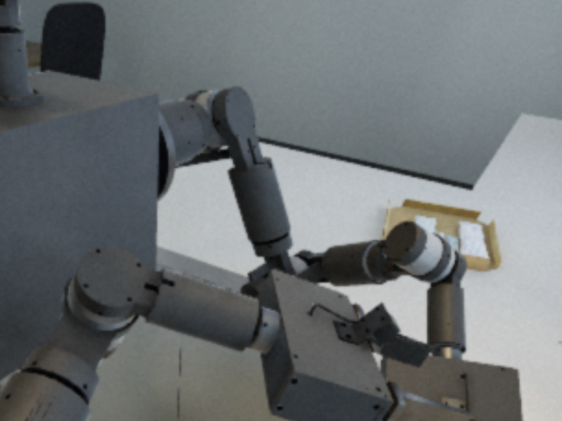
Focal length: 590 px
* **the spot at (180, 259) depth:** 51 in.
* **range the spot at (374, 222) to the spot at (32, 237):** 44 in.
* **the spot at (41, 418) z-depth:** 15 in.
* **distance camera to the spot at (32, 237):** 22 in.
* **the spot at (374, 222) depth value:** 62 in.
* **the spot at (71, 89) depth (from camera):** 26 in.
